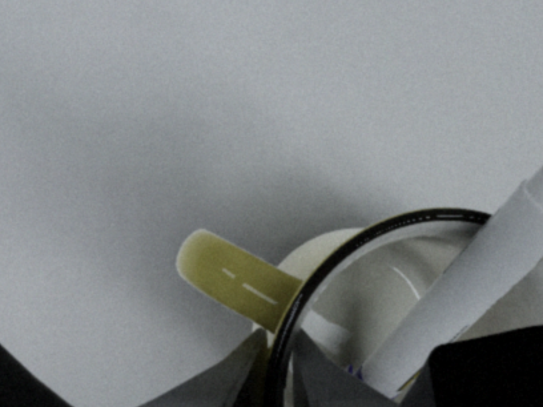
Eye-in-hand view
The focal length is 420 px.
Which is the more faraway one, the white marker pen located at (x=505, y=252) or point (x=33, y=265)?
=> Point (x=33, y=265).
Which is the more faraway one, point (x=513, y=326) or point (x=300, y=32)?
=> Point (x=300, y=32).
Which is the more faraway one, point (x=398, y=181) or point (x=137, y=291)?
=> Point (x=398, y=181).
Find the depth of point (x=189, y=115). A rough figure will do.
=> 0.19 m.
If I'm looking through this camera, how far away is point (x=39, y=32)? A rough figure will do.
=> 0.18 m.
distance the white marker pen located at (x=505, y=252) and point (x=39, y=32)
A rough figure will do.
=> 0.19 m.
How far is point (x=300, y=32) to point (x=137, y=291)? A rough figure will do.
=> 0.14 m.
